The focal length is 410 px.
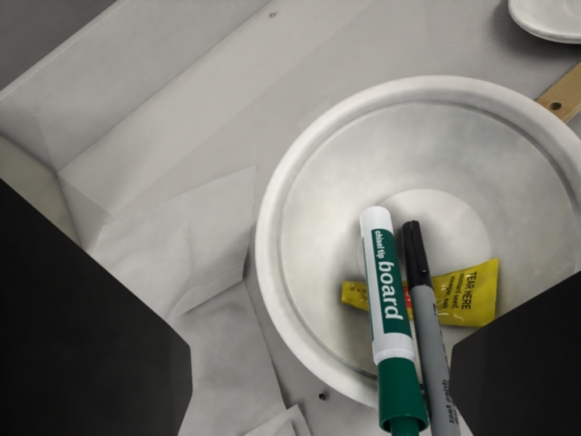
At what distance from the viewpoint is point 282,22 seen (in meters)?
0.50

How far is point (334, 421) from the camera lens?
242mm

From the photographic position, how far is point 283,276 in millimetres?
213

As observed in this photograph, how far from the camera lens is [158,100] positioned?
518 mm

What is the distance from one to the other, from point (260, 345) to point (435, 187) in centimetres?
15.8

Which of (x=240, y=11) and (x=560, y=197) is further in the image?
(x=240, y=11)

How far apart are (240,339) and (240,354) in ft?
0.04

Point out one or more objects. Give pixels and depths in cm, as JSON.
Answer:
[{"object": "green marker", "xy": [380, 300], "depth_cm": 18.4}, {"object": "gray black pen", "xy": [422, 309], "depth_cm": 18.2}]

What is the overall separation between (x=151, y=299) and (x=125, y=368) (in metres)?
0.31

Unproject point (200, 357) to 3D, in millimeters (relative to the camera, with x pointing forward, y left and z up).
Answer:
(293, 65, -101)

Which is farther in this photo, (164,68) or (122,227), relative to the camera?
(164,68)

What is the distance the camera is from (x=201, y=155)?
42.5 cm

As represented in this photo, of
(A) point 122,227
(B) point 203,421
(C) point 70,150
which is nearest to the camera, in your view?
(B) point 203,421

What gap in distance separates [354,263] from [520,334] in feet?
0.59

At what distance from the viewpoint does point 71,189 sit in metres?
0.48

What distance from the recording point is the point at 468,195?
227 mm

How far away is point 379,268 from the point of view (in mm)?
197

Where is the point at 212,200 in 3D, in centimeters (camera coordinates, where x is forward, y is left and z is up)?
(38.2, 7.3, 1.6)
